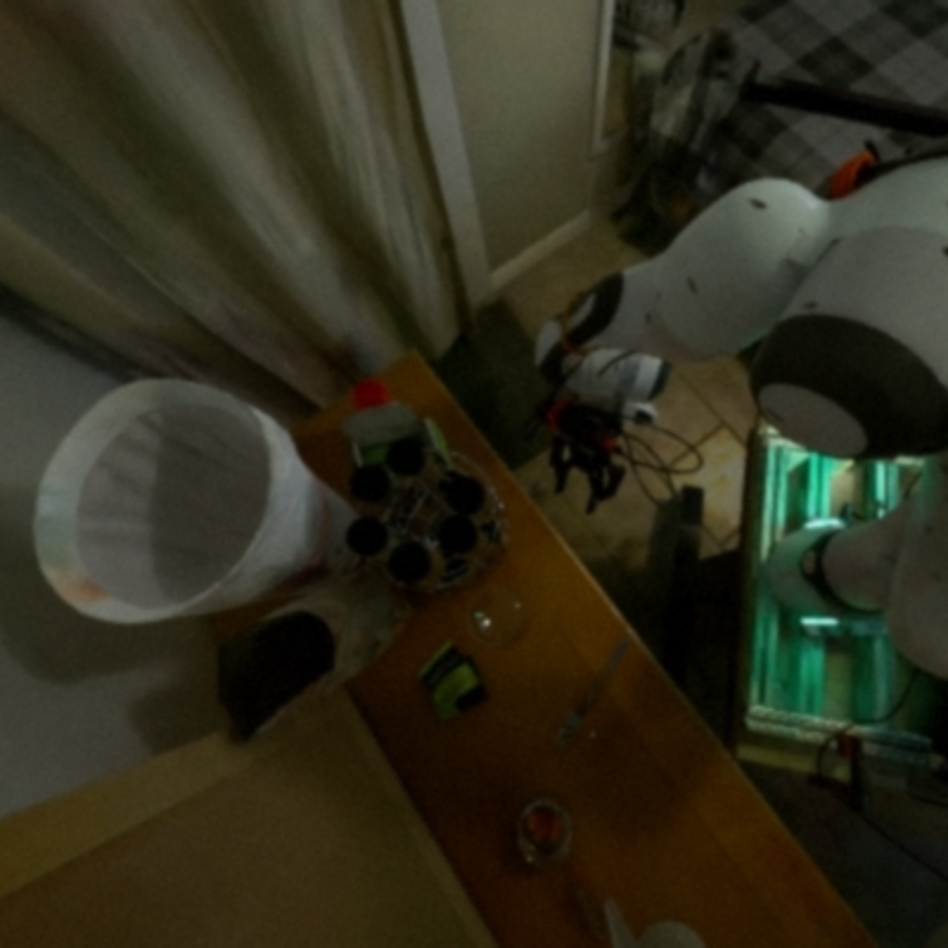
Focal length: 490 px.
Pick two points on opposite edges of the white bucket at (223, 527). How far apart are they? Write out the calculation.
Real size: about 23.9 cm
Opposite edges: (173, 379), (208, 613)
Apparent size = sqrt((208 - 173)^2 + (613 - 379)^2) = 237 px
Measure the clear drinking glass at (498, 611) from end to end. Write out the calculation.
Real size: about 8.4 cm
Opposite edges: (498, 583), (498, 648)
Apparent size = 648 - 583 = 65 px
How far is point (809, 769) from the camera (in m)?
0.780
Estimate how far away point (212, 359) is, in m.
1.159
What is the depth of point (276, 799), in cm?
49.2
